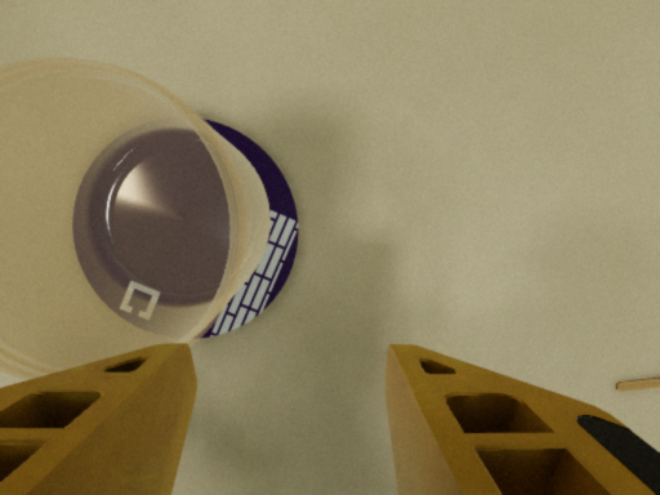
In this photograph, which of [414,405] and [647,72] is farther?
[647,72]

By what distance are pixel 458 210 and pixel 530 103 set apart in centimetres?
7.0

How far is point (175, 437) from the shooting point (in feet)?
0.260

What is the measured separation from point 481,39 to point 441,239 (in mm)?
109

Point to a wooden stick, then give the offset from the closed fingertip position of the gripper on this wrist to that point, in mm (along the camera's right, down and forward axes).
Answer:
[634, 384], offset (188, 57, 159)

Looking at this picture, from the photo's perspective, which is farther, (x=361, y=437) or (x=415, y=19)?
(x=361, y=437)

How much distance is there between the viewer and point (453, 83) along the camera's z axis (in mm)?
225

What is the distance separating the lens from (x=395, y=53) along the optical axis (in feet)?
0.729

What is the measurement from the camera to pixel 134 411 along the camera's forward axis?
0.063 metres

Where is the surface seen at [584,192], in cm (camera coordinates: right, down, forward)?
(14.3, -3.1, 23.4)

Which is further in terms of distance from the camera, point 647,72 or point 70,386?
point 647,72

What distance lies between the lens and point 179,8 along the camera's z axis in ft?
0.704

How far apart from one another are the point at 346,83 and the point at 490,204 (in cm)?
10.4

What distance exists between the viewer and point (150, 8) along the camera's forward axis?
214mm

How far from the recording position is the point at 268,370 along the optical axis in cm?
23.5

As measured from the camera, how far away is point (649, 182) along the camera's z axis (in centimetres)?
23.6

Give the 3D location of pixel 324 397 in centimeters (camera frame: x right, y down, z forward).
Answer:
(-0.3, 8.6, 23.8)

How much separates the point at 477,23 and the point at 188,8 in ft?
0.499
